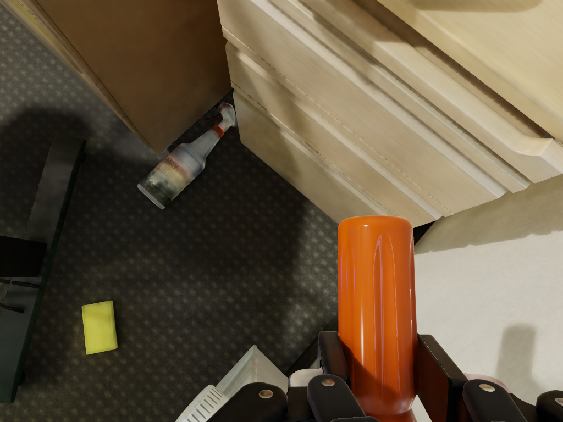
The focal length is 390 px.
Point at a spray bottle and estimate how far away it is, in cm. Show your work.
Location: (175, 176)
Opposite edges: (149, 198), (234, 111)
Size in pixels = √((234 − 149)² + (198 − 111)²) = 122 px
Real size ≈ 30.8 cm
Depth = focal length × real size / size in pixels = 390 × 30.8 / 122 = 98.5 cm
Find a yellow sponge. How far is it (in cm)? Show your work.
Location: (99, 320)
Opposite edges: (96, 302), (102, 351)
Size in pixels = √((102 − 96)² + (351 − 302)²) = 49 px
Real size ≈ 11.3 cm
Depth = focal length × real size / size in pixels = 390 × 11.3 / 49 = 89.9 cm
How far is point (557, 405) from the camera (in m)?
0.104
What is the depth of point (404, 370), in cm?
13.7
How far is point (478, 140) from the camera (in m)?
0.355
